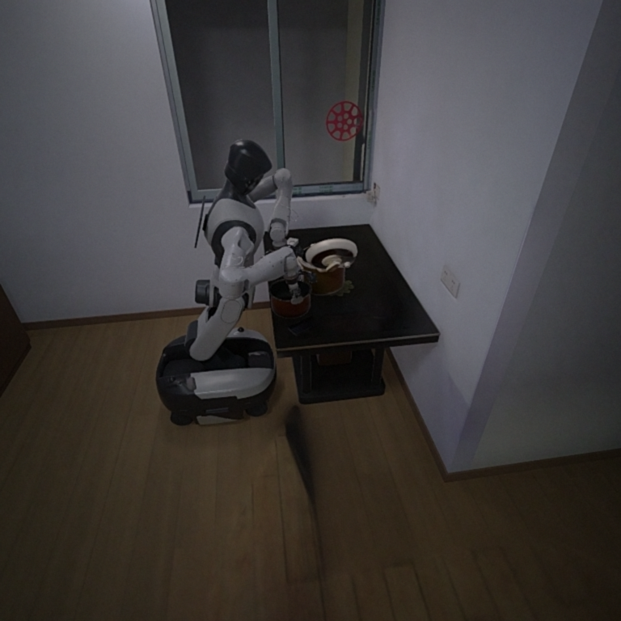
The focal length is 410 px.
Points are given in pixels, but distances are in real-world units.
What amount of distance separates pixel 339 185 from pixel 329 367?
54.66 inches

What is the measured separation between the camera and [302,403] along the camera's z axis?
106.53 inches

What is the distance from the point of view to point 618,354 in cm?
184.7

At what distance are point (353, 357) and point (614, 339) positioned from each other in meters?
1.589

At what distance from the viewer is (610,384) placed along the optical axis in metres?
1.970

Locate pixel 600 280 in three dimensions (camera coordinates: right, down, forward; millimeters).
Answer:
(1117, -114, 1571)

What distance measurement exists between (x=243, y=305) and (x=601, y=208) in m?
1.658

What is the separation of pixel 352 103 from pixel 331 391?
78.11 inches

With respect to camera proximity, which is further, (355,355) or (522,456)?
(355,355)

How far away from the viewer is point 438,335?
2145mm

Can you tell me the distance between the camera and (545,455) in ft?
7.439

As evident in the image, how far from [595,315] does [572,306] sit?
0.145m

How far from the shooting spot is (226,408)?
2.458 m

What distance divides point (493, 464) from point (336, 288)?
130.9 cm

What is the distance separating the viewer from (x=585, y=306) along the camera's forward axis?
1.641m

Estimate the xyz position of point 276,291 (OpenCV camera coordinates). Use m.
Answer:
(-0.193, -0.109, 2.345)

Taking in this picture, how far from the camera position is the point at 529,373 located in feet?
6.007

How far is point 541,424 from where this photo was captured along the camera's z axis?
6.827 feet

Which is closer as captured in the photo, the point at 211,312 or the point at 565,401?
the point at 565,401

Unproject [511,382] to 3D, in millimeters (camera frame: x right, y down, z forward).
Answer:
(911, 325, 1849)

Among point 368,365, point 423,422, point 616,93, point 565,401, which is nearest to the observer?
point 616,93

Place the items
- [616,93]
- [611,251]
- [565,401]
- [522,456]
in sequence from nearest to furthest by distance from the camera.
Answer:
[616,93]
[611,251]
[565,401]
[522,456]

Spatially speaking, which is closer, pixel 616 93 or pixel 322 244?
pixel 616 93
